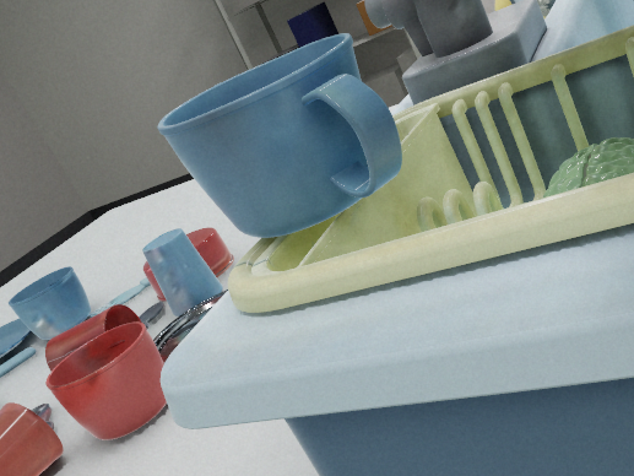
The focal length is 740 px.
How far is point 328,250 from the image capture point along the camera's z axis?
19.6 cm

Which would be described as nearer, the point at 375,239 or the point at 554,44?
the point at 375,239

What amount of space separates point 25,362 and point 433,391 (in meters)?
0.542

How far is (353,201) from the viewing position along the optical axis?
0.671 ft

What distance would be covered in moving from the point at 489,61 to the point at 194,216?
580 millimetres

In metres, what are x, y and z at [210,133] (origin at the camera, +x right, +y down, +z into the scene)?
(-0.027, -0.026, 0.189)

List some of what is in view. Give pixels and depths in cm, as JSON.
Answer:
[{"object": "red cup", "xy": [103, 400], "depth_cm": 38.3}, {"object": "blue cup", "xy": [319, 130], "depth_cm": 19.1}, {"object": "yellow-green dish rack", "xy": [286, 275], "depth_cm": 17.6}]

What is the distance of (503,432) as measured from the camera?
169 mm

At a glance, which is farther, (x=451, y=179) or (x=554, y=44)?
(x=554, y=44)

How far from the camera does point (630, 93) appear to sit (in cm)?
25.1

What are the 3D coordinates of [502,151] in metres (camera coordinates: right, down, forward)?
(0.068, -0.032, 0.270)

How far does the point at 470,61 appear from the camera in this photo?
0.291 metres

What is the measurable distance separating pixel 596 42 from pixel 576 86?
1.6 centimetres

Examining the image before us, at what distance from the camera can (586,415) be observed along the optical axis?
0.158 metres

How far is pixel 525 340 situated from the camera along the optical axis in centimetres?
13.0

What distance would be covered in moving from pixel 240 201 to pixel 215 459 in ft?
0.572

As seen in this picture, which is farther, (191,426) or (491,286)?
(191,426)

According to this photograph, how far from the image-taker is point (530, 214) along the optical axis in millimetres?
143
